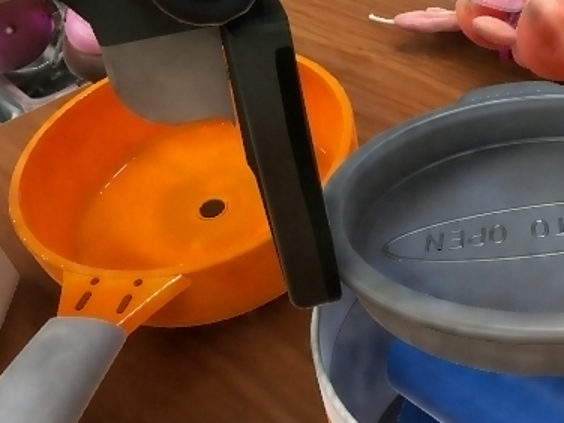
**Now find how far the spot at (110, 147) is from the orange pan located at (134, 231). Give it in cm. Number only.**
3

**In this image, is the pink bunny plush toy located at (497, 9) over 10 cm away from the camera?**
Yep.

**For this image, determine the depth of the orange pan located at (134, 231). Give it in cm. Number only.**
23

